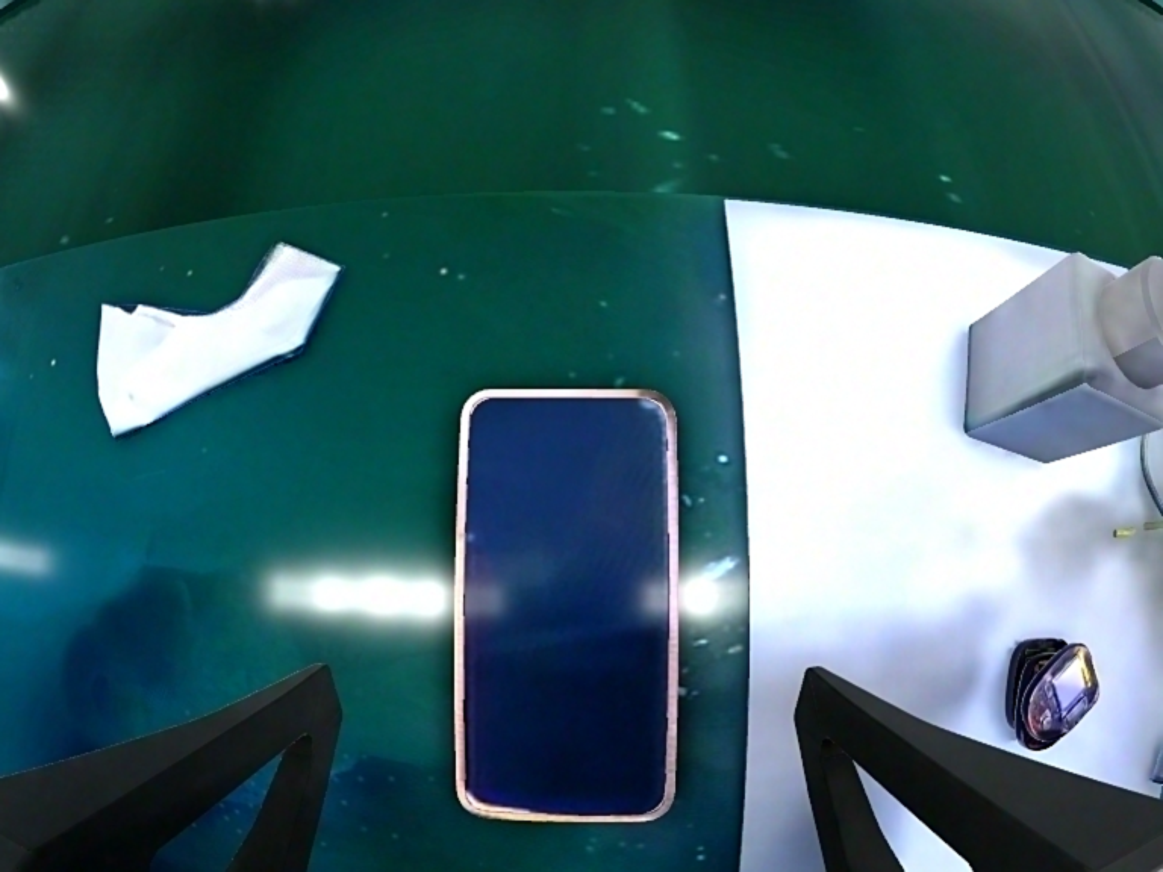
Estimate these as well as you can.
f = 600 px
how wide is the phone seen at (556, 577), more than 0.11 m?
no
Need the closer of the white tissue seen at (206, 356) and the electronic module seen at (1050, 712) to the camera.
the electronic module
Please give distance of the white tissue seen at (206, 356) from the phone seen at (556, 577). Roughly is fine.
0.18 m
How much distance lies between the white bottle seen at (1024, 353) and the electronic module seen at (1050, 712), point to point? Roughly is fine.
0.14 m
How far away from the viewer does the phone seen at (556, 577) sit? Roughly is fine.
0.20 m
